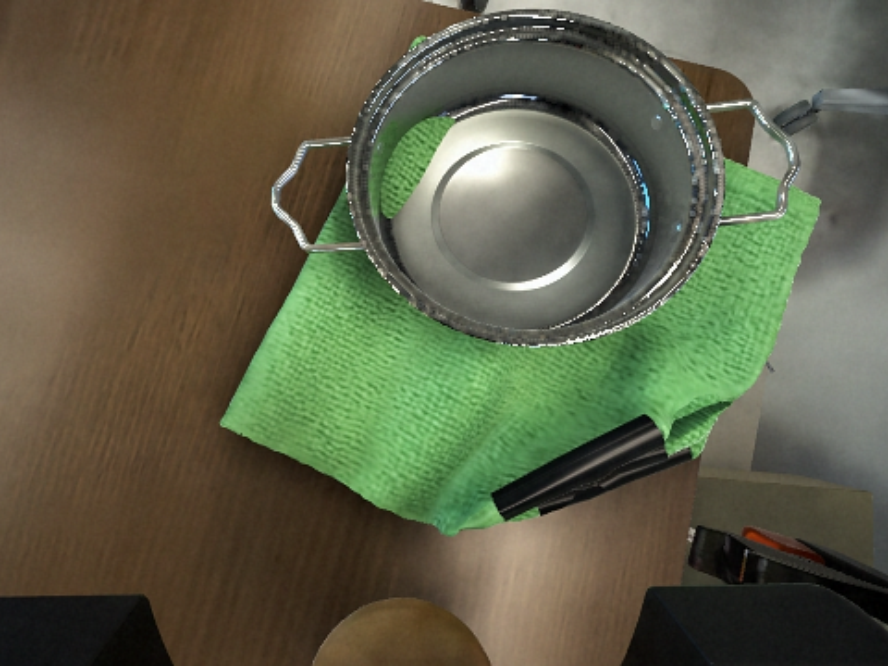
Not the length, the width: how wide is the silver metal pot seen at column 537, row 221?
About 101 mm
